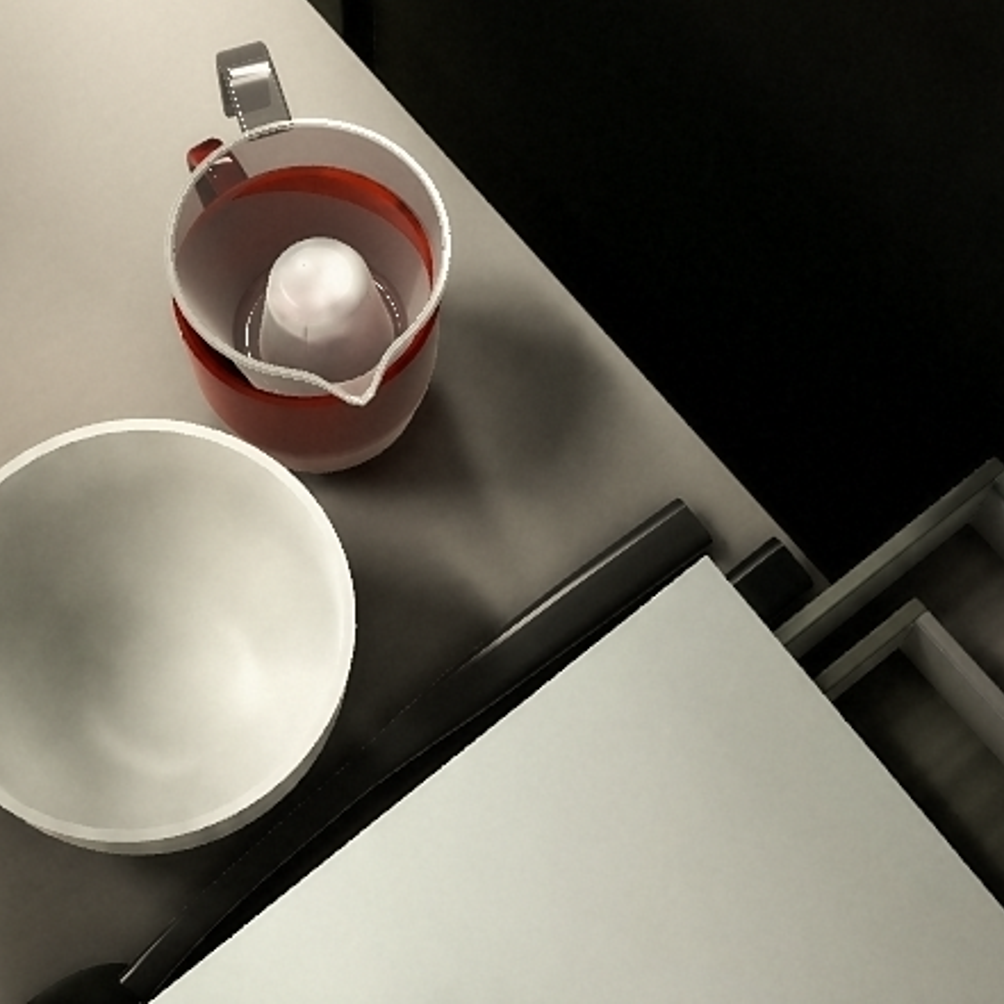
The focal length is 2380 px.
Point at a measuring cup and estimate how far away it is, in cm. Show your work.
Location: (217, 249)
Endpoints: (195, 166), (416, 333)
Apparent span = √((416 − 195)² + (333 − 166)²) = 277 px
Real span ≈ 8.7 cm
Distance = focal length × real span ÷ apparent span = 2380 × 8.7 ÷ 277 = 74.8 cm
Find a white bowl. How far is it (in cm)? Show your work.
Location: (128, 722)
Endpoints: (134, 419), (134, 853)
Apparent span = 853 − 419 = 434 px
Real span ≈ 13.1 cm
Distance = focal length × real span ÷ apparent span = 2380 × 13.1 ÷ 434 = 71.8 cm
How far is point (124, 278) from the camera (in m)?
0.819
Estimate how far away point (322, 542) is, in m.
0.715
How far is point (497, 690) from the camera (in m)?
0.752
